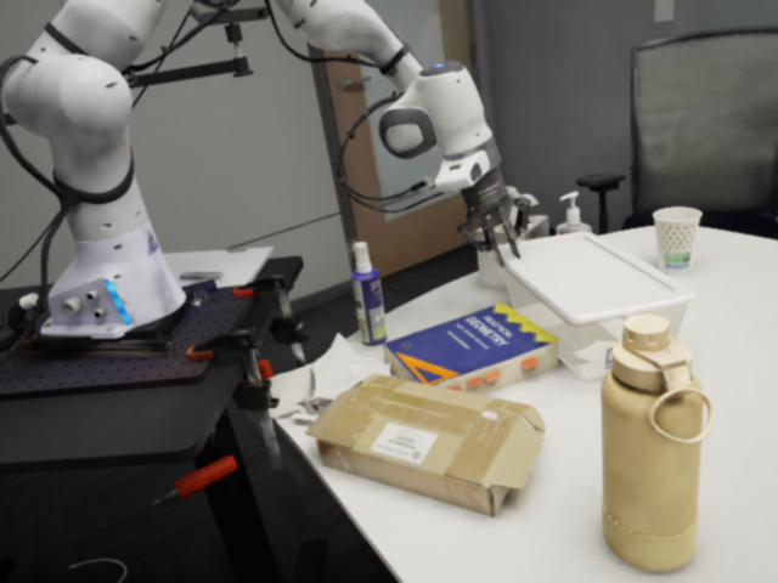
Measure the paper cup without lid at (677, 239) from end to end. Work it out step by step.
Actual size ≈ 13.4 cm
Edges: (677, 207), (677, 273)
Apparent size = 273 − 207 = 66 px
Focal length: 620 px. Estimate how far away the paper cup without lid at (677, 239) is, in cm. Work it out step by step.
Distance from the camera = focal length × actual size ÷ apparent size = 620 × 13.4 ÷ 66 = 125.9 cm
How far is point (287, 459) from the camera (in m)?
2.059
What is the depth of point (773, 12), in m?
2.094
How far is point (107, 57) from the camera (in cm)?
89.8
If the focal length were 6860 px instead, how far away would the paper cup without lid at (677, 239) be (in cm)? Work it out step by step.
Distance from the camera = focal length × actual size ÷ apparent size = 6860 × 13.4 ÷ 66 = 1392.8 cm
